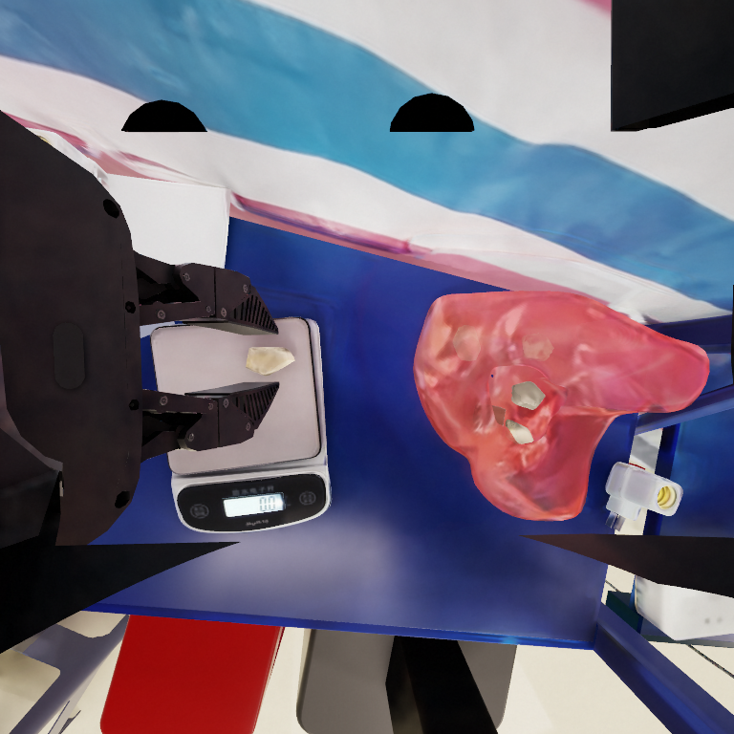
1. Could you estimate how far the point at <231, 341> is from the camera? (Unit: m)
0.221 metres
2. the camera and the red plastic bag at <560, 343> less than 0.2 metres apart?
no
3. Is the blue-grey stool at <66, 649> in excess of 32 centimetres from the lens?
yes
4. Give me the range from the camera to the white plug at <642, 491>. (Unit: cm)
28.4 centimetres
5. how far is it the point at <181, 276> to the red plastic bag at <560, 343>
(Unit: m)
0.290 metres
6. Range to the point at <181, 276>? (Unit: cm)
10.3 centimetres
